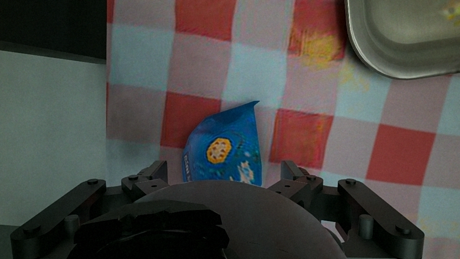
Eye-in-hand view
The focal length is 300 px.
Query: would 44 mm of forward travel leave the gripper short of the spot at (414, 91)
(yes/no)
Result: No.
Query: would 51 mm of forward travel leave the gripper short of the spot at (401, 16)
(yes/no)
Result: No.
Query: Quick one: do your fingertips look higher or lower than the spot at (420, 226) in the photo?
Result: Higher.
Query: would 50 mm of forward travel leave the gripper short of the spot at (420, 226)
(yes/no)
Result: No.
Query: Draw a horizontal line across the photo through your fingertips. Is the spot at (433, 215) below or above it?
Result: Below.
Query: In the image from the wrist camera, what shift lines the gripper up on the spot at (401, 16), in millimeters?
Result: Right: 126 mm and up: 107 mm.
